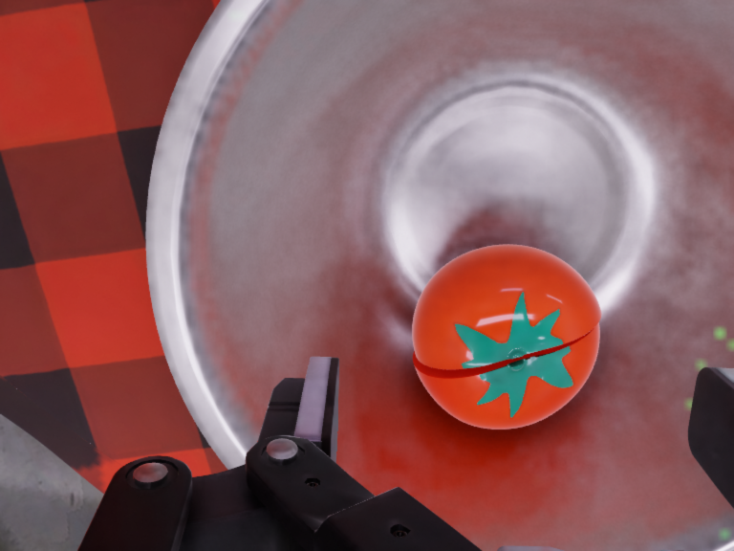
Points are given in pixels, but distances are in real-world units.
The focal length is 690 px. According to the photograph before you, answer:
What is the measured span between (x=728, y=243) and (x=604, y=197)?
4.1cm

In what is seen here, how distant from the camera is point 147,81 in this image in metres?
0.227

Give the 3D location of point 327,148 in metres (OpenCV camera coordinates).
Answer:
(-0.012, -0.040, 0.216)

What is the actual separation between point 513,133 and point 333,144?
60mm

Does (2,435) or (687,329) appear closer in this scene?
(687,329)

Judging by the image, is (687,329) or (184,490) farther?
(687,329)

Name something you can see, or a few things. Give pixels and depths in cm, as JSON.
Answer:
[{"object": "red tomato toy", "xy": [447, 324], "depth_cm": 20.4}]

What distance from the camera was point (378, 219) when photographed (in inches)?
9.35

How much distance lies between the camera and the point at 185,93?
154 millimetres

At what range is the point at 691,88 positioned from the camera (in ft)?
0.681

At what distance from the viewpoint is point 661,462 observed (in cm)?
21.3

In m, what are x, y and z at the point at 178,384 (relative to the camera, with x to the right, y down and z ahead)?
(-0.048, 0.028, 0.176)

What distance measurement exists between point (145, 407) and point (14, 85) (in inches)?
4.83

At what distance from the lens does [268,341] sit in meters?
0.202

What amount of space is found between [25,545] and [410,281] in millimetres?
1201

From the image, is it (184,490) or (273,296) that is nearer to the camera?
(184,490)

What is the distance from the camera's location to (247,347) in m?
0.192

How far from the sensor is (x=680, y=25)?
194 mm
